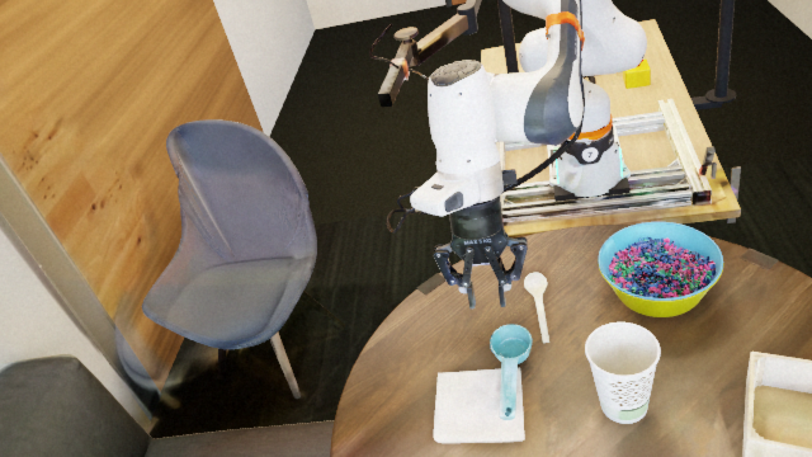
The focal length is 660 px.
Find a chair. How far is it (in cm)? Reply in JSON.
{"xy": [223, 267], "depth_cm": 237.0}
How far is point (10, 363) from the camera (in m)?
1.720
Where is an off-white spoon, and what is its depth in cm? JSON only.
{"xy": [533, 281], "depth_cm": 109.1}
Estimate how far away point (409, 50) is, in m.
1.155
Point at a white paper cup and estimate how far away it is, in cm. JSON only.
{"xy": [623, 399], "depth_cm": 81.3}
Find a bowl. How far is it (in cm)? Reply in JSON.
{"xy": [683, 235], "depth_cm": 102.4}
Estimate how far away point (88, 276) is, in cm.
220.5
